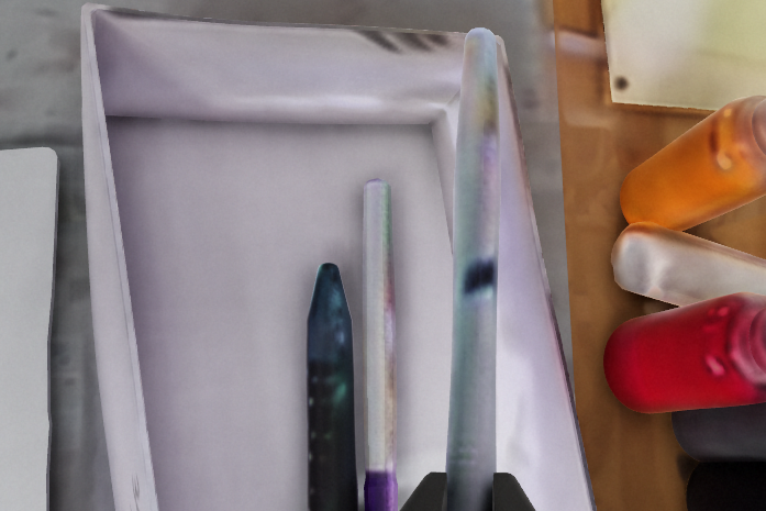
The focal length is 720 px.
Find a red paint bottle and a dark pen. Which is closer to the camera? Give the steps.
Red paint bottle: pixel (643, 371), depth ≈ 24.0 cm
Dark pen: pixel (322, 319), depth ≈ 21.0 cm
Depths: 21.0 < 24.0
Answer: dark pen
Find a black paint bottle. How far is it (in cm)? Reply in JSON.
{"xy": [757, 499], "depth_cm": 23.1}
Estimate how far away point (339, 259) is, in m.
0.23
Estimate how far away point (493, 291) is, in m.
0.12
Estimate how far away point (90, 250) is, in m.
0.19
